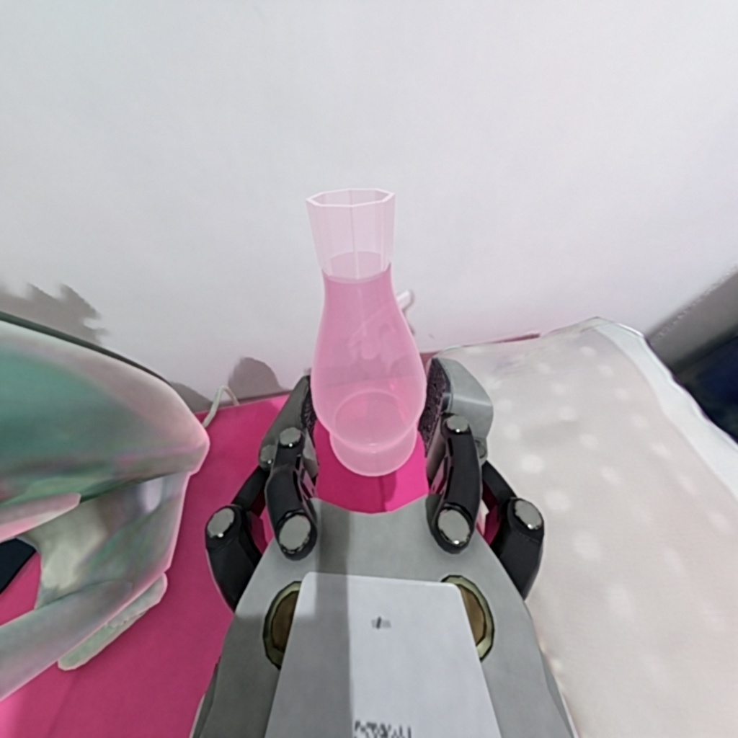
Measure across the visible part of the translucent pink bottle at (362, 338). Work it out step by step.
Physical span: about 15.0 cm
Edge pixels: (343, 189), (380, 474)
Span in the image = sqrt((380 - 343)^2 + (474 - 189)^2) = 287 px
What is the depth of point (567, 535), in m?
0.128
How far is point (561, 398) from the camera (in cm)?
18.1
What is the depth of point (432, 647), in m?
0.045
